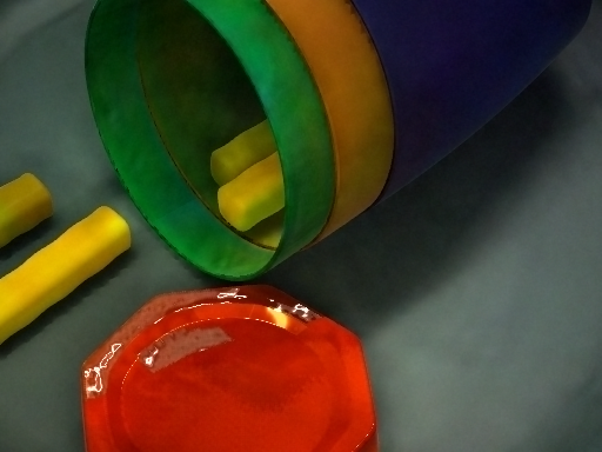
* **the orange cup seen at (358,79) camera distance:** 51.4 centimetres.
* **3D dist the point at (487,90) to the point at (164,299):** 9.4 centimetres.
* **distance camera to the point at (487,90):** 54.5 centimetres.
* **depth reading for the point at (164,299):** 53.2 centimetres.
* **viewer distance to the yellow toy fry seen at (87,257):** 54.8 centimetres.
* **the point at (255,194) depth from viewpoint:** 55.1 centimetres.
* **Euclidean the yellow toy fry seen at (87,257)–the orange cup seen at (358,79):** 8.4 centimetres.
